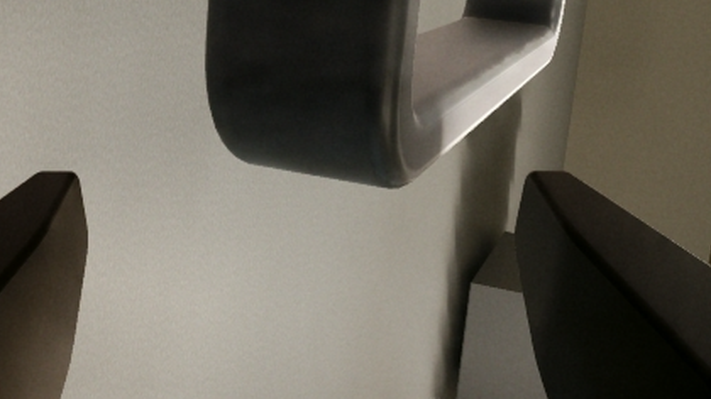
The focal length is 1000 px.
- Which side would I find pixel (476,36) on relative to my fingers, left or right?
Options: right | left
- right
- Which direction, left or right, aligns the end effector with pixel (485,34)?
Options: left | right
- right
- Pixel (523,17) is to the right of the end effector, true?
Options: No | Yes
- Yes
